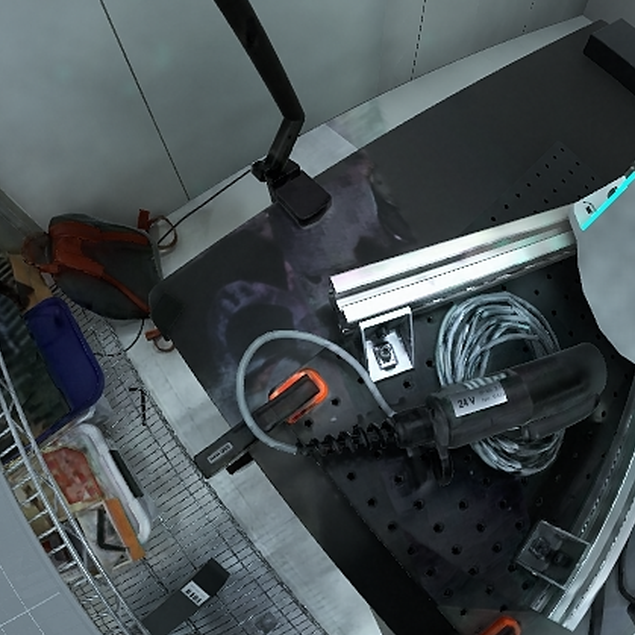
Which is the far one, the black cylinder at pixel (573, 384) or the rucksack at pixel (96, 265)?
=> rucksack
What's the distance from my viewpoint to the surface at (419, 449)? Answer in cm. Just the number.
=> 27.5
how about the surface at (214, 14), is it farther than 130cm from the camera
=> No
